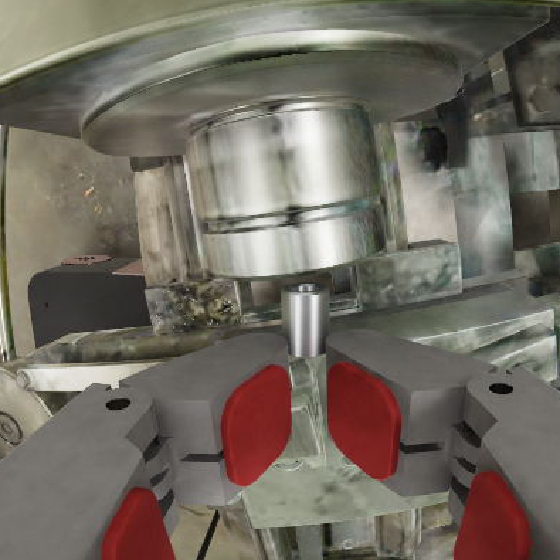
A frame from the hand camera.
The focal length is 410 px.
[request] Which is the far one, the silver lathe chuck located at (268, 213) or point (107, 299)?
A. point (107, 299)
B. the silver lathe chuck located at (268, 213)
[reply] A
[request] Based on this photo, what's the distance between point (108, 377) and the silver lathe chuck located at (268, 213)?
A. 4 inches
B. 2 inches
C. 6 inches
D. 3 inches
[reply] C
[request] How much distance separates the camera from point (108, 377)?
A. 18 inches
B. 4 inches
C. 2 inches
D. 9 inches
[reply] D
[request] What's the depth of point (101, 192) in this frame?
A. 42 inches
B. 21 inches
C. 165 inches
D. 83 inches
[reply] A
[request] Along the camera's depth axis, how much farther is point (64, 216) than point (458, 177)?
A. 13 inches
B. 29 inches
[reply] B
